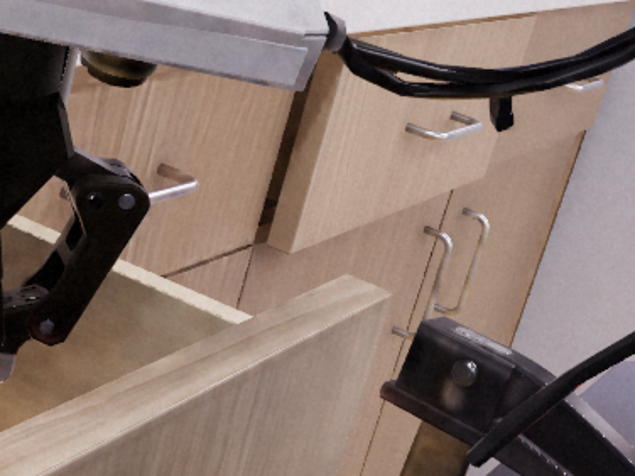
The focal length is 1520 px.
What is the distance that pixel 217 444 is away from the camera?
1.432 feet

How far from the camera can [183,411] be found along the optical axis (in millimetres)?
404

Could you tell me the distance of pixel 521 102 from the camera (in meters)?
1.490

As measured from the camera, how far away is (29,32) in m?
0.352

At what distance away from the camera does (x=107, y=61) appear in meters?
0.374

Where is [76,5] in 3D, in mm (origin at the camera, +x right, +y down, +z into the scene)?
(-55, -53, 350)

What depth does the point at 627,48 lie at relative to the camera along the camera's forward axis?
42.7 cm

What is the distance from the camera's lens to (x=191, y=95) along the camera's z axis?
0.884 metres

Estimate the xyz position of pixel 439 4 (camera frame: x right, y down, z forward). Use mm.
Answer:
(88, -169, 1127)

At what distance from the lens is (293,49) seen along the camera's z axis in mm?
370

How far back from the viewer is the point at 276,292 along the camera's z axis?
112.7cm

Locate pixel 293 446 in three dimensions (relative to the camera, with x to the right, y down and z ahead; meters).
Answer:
(-0.008, 0.069, 0.501)

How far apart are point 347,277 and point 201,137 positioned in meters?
0.391
